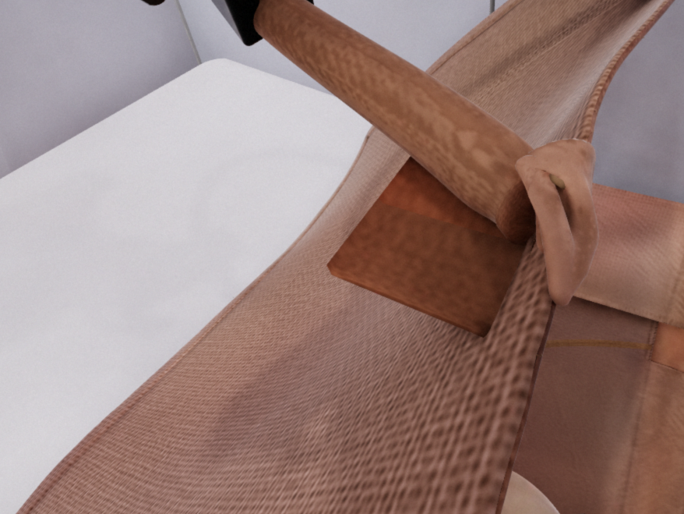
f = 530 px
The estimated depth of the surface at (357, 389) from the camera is 4.5 in.
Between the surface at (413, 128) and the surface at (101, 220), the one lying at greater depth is the surface at (101, 220).
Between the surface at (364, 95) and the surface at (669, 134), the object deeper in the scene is the surface at (669, 134).
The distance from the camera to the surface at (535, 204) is 2.8 in.
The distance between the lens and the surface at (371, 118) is 4.0 in.
